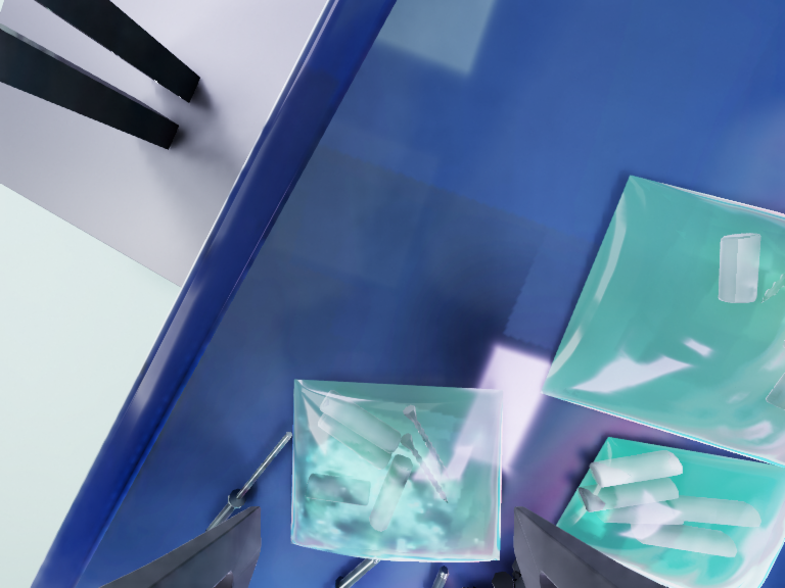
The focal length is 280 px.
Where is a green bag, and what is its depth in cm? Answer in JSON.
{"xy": [355, 439], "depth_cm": 7.6}
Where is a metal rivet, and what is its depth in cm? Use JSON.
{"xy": [240, 499], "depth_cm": 8.9}
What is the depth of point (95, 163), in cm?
53.4
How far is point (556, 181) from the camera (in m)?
0.074
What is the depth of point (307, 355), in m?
0.083
